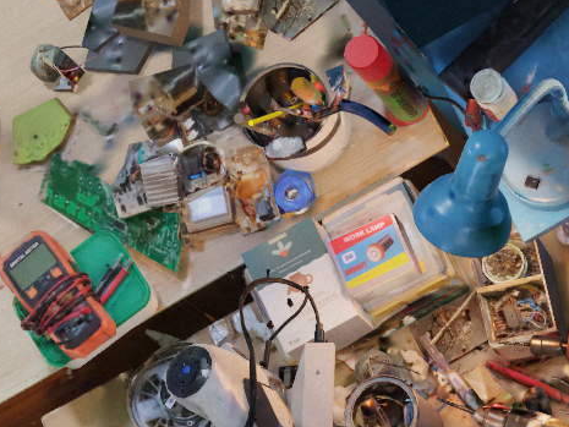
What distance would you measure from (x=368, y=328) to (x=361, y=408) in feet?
0.39

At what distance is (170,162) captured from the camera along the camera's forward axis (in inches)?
175.45

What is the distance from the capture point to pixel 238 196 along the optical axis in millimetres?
4492

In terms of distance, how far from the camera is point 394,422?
4.33m

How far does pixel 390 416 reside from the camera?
4329mm

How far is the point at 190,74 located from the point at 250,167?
5.91 inches

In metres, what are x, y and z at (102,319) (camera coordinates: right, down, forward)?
(-0.240, 0.140, 4.396)

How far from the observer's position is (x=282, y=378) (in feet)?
14.04

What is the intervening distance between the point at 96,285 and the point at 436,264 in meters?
0.47

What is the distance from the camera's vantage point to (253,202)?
4.50 metres

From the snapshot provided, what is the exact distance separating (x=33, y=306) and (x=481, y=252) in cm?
70.0

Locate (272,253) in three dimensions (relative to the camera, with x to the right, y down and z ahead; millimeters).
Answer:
(-16, 53, 4361)

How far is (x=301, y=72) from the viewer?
441.4cm

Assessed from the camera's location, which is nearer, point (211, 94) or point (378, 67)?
point (378, 67)

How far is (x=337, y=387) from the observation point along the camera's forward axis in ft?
14.63
